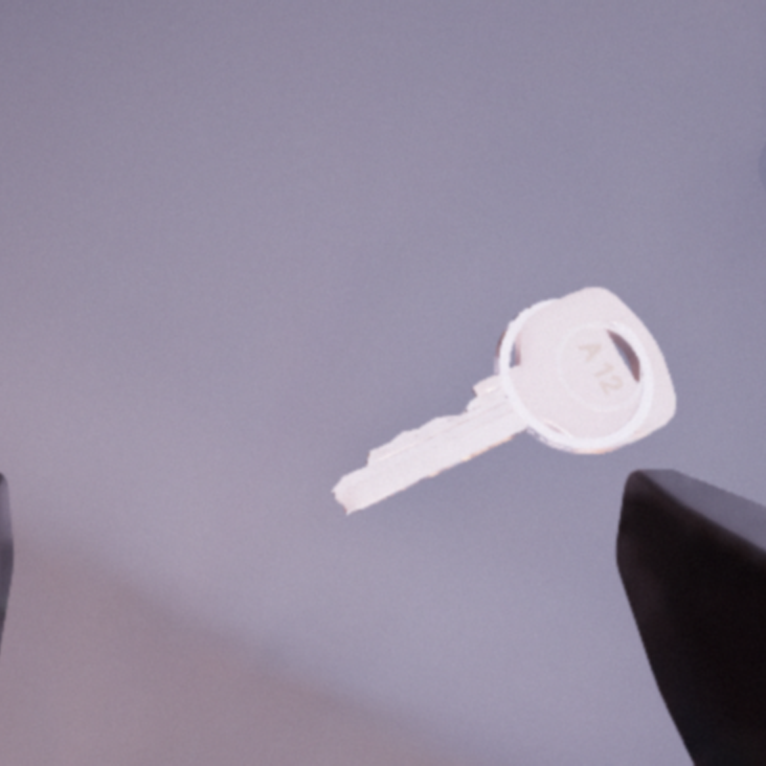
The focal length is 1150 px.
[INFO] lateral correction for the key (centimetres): right: 4
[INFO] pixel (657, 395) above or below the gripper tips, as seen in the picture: above
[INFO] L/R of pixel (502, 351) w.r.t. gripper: right
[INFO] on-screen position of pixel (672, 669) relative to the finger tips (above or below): below
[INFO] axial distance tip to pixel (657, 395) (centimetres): 7
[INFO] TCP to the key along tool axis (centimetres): 7
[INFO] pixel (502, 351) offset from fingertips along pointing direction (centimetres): 7
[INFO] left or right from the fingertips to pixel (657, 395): right
